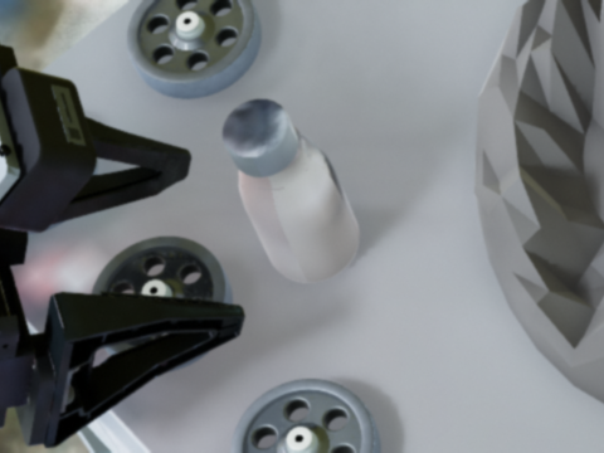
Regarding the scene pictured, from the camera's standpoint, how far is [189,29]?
1.07m

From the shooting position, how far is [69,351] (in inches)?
35.59

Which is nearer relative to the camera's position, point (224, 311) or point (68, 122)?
point (68, 122)

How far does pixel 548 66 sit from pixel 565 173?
0.135 ft

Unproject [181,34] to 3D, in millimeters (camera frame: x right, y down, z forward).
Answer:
(-49, -78, 1071)

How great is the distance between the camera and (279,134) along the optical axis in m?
0.95

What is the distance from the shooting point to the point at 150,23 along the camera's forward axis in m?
1.08

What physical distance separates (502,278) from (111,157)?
0.499ft

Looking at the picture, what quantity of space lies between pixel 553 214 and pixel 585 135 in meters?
0.05

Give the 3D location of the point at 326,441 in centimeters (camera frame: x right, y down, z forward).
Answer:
(0.9, 7.8, 96.3)

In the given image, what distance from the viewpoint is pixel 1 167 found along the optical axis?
0.87 m

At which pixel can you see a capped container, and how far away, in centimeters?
(302, 175), 96.5 centimeters

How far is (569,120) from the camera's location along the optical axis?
1009 millimetres

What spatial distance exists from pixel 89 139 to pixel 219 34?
203mm

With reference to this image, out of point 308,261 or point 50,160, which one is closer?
point 50,160

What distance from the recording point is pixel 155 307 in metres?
0.93

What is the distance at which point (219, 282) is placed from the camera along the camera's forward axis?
1.01 metres

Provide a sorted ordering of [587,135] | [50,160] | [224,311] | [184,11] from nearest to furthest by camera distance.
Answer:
[50,160]
[224,311]
[587,135]
[184,11]
